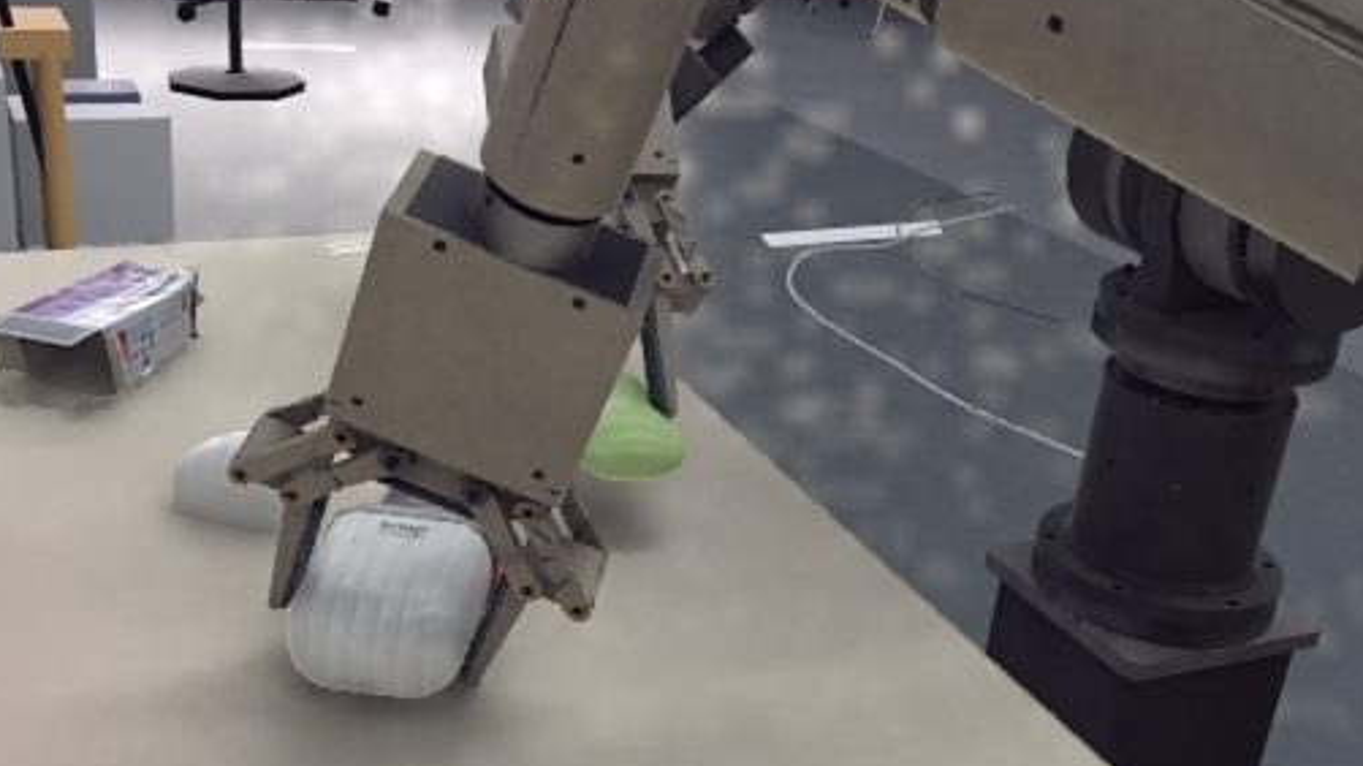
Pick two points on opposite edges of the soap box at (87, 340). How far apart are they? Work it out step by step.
Actual size ≈ 10.8 cm
Edges: (17, 369), (200, 295)
Size in the image = √((200 − 17)² + (369 − 295)²) = 197 px
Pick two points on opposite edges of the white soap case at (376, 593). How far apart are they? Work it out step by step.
Actual size ≈ 6.5 cm
Edges: (310, 563), (472, 637)
Size in the image = √((472 − 310)² + (637 − 563)²) = 178 px
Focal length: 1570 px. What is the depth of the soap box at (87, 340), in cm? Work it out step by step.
Depth = focal length × actual size / size in the image = 1570 × 10.8 / 197 = 86.1 cm
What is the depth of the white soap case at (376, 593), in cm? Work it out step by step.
Depth = focal length × actual size / size in the image = 1570 × 6.5 / 178 = 57.3 cm
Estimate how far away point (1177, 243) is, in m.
0.79
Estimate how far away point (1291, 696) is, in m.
2.15
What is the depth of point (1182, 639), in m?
0.84
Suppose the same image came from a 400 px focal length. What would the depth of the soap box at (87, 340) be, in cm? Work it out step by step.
Depth = focal length × actual size / size in the image = 400 × 10.8 / 197 = 21.9 cm
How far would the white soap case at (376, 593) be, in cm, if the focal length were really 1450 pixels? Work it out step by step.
Depth = focal length × actual size / size in the image = 1450 × 6.5 / 178 = 52.9 cm
